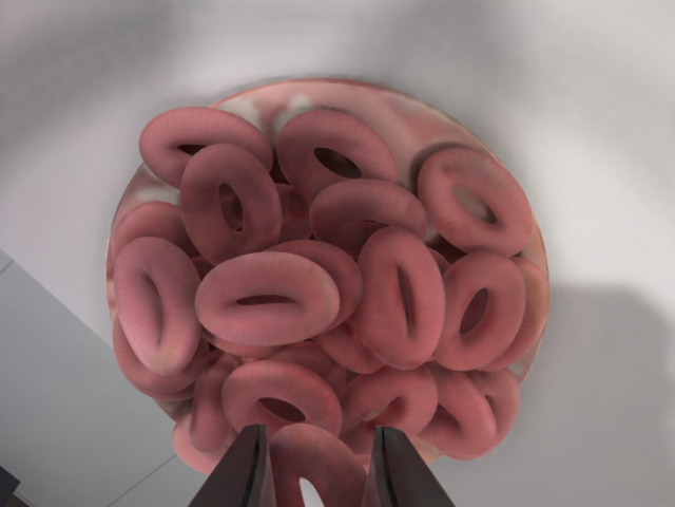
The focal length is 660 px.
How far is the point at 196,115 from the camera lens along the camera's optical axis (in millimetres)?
130

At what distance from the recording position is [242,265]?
120mm

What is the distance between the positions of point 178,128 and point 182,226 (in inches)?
0.82

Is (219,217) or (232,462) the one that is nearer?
(232,462)

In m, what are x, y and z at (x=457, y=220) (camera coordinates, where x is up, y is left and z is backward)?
(0.007, -0.024, -0.133)

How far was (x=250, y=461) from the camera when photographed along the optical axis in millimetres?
84

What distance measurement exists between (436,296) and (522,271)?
0.071 feet

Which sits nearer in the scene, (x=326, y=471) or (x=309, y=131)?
(x=326, y=471)

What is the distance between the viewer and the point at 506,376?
14.8cm

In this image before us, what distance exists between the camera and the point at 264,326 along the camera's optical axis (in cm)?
12.1

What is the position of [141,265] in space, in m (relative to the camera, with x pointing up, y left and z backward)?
(-0.002, 0.039, -0.132)

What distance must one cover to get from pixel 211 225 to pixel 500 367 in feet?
0.228

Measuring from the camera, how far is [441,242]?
0.144m

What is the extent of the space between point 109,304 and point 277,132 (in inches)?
2.29

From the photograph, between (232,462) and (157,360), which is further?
(157,360)

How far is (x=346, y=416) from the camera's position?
144 mm

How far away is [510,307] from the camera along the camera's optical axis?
13.1 centimetres
